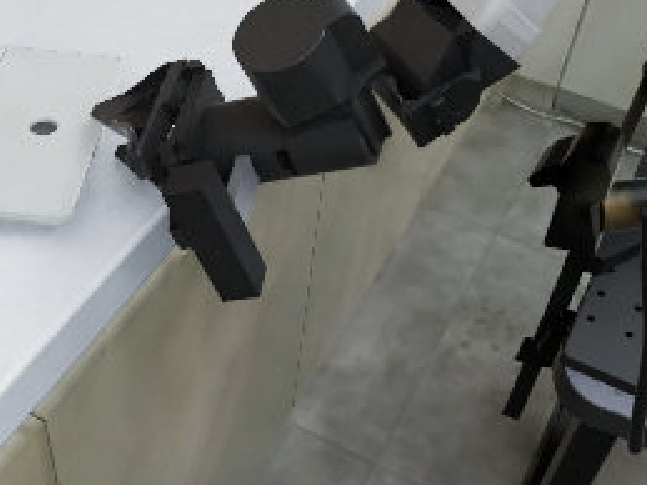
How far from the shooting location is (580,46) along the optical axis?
199.9 centimetres

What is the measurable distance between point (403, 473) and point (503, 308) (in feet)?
1.335

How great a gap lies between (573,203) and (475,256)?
4.464 ft

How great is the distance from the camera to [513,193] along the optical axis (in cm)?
198.9

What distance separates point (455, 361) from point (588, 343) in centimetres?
95.9

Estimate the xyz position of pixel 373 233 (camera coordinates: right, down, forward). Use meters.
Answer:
(0.075, -0.014, 1.435)

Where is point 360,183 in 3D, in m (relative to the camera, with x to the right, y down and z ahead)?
(0.048, -0.076, 1.235)

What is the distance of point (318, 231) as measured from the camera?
113.0 centimetres

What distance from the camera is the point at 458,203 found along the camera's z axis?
1952 millimetres

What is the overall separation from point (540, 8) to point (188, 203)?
0.241 metres

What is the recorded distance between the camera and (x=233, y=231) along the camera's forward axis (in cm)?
55.4

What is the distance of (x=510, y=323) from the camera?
1.748m

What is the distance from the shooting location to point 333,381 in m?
1.624

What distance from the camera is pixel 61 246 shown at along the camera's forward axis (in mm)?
638
